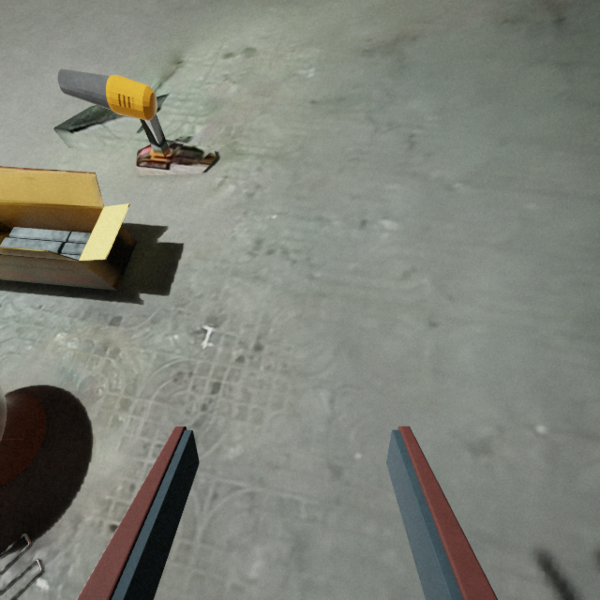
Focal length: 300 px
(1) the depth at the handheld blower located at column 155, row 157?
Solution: 1041 millimeters
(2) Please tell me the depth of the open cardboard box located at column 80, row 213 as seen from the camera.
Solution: 835 millimeters
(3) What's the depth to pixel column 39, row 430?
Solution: 720 millimeters
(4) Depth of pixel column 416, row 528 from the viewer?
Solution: 93 millimeters
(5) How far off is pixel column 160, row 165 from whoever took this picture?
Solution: 1027 millimeters
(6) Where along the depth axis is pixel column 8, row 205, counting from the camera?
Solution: 840 millimeters
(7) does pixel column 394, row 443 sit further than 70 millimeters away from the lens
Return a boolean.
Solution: True
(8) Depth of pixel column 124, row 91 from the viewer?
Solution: 812 millimeters
